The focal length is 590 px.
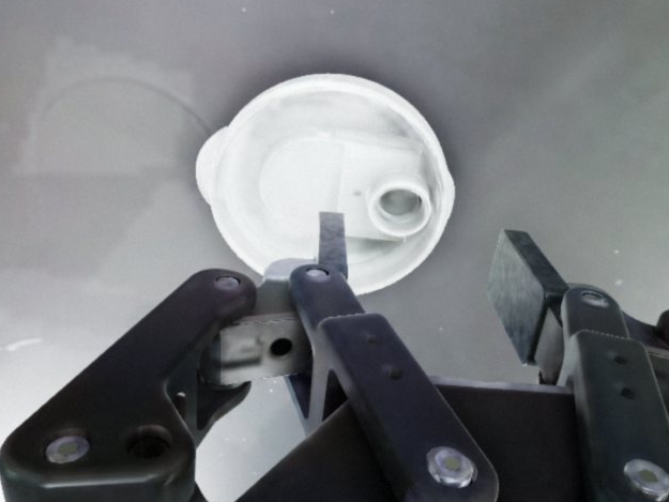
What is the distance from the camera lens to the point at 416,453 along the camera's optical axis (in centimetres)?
7.5

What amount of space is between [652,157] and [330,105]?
12.3 cm

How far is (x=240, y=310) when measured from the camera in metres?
0.11

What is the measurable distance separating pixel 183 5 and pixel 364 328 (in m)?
0.14

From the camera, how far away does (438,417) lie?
0.08 metres

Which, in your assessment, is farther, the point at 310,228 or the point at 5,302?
the point at 5,302

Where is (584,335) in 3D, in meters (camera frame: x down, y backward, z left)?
(0.015, -0.105, -0.044)

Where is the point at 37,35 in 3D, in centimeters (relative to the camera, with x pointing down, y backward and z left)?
(-7.3, -19.9, 10.0)

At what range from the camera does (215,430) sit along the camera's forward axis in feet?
1.01

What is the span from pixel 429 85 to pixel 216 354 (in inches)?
5.21

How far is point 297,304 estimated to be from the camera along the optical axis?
0.12 m

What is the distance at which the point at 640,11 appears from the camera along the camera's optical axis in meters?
0.19

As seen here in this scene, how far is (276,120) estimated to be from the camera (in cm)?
21.3

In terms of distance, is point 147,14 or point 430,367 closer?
point 147,14

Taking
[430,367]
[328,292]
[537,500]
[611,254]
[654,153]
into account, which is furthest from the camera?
[430,367]

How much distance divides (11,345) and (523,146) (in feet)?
0.80

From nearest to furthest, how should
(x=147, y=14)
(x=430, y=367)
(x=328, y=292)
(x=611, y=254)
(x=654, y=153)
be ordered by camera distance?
(x=328, y=292) → (x=147, y=14) → (x=654, y=153) → (x=611, y=254) → (x=430, y=367)

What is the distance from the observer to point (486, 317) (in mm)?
266

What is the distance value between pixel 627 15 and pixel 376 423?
177 millimetres

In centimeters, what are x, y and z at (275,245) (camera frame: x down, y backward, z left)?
(-0.2, -24.0, 2.4)

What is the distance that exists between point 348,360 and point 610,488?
0.04m

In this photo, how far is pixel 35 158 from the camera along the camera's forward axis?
22.4 centimetres

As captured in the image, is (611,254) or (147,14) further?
(611,254)
